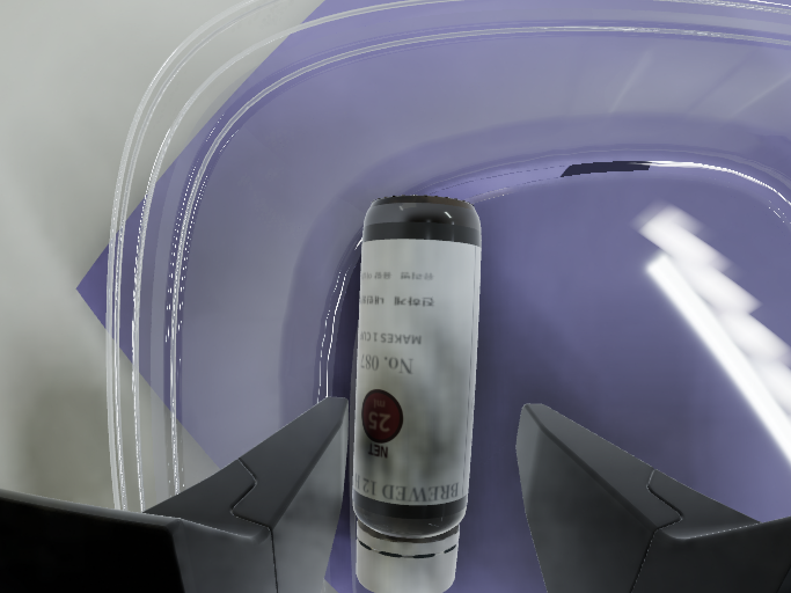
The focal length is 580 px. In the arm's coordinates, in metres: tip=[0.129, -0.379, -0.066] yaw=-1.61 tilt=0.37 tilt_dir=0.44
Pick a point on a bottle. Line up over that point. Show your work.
Bottle: pixel (429, 233)
Spot straight below the gripper: (440, 413)
Error right in the image ≈ -0.002 m
Error up in the image ≈ 0.036 m
Image right, in the arm's axes = (cos(yaw), sin(yaw)) = (cos(-1.61), sin(-1.61)) = (-0.039, -0.999)
Image up, in the arm's axes = (-sin(yaw), cos(yaw)) = (0.999, -0.039)
Move = error right × image right + error up × image up = -0.002 × (-0.039, -0.999) + 0.036 × (0.999, -0.039) = (0.036, 0.001) m
Goal = tip + move = (0.129, -0.379) + (0.036, 0.001) = (0.165, -0.378) m
Distance to move = √(0.036² + 0.001²) = 0.036 m
Lined up before the move (within 0.02 m)? 0.036 ≥ 0.02, so no
